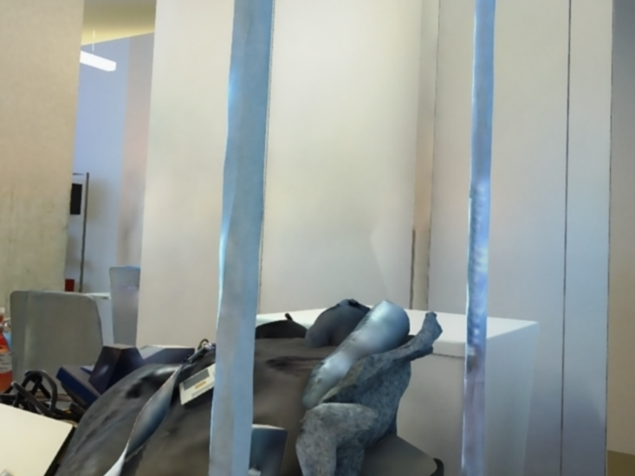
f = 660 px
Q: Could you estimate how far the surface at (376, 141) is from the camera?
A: The camera is 1.61m from the surface at (376, 141).
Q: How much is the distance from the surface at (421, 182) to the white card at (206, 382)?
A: About 0.99m, straight-line.
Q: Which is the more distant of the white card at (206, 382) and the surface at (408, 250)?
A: That would be the surface at (408, 250).
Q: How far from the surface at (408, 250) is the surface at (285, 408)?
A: Estimated: 0.99m.
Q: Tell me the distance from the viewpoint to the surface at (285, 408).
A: Roughly 0.60m.
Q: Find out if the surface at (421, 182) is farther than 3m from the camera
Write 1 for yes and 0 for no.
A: 0
